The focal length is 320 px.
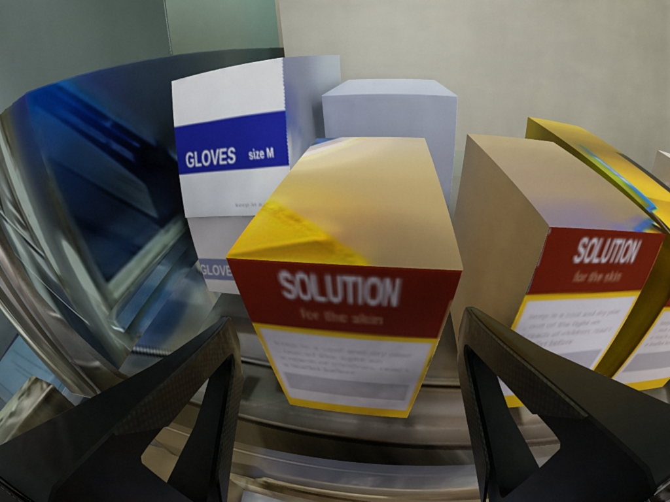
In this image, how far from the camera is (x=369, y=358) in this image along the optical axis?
8.9cm

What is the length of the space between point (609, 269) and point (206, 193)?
224mm

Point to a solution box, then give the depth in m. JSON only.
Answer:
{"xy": [332, 334], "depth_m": 0.084}

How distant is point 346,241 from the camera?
7.2 centimetres

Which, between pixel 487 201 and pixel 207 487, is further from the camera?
pixel 487 201

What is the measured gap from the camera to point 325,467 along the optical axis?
0.384ft

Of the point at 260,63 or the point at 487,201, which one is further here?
the point at 260,63

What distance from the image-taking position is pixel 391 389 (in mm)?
102

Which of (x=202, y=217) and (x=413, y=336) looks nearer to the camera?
(x=413, y=336)

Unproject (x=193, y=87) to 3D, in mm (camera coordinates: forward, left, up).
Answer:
(170, 91, 105)

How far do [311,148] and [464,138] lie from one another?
0.348 metres

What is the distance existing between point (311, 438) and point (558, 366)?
103mm

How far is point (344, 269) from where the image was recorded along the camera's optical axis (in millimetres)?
66

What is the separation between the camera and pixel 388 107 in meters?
0.209

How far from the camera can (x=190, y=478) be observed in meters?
0.067

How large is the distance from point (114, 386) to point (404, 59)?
43.6 centimetres

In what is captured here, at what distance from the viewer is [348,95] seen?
0.209 m

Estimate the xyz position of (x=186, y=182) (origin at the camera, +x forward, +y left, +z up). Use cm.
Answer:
(20.2, 10.5, 4.8)
